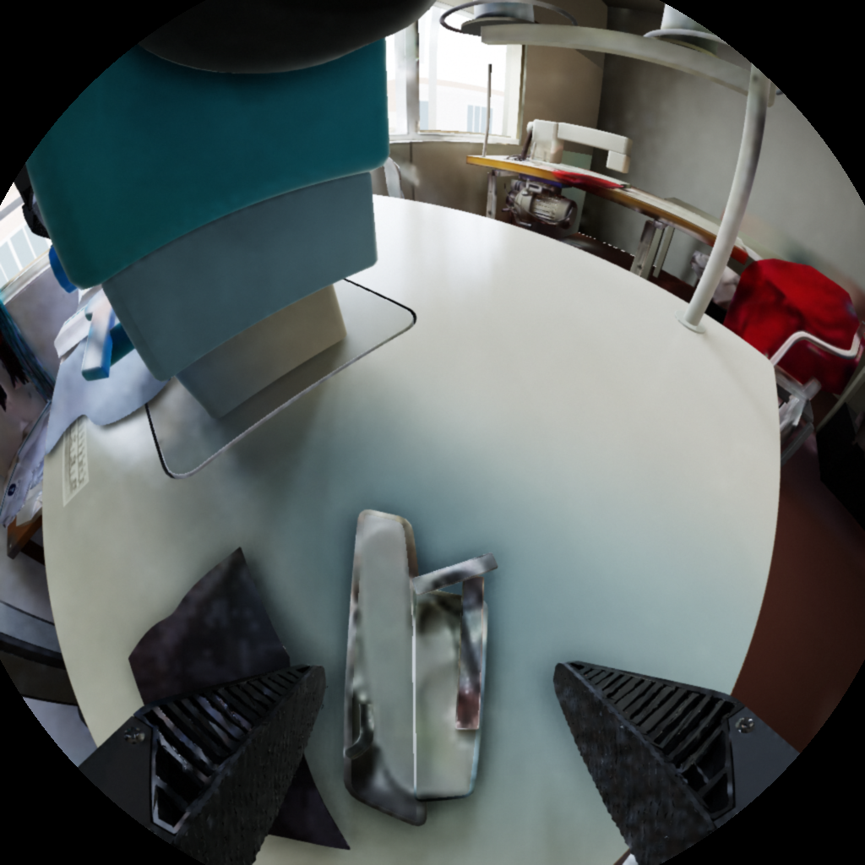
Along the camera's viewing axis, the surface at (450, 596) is 10.0 centimetres out.
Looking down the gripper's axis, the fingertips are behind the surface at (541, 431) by 6.7 centimetres.
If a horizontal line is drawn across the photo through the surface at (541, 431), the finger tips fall below it.
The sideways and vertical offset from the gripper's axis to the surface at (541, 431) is 4.9 centimetres to the right and 7.4 centimetres up.
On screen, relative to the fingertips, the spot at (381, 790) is lower.
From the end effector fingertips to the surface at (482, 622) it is 2.0 centimetres.
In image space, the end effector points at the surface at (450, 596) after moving up.
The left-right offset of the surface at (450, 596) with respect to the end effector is 0.3 centimetres to the right.
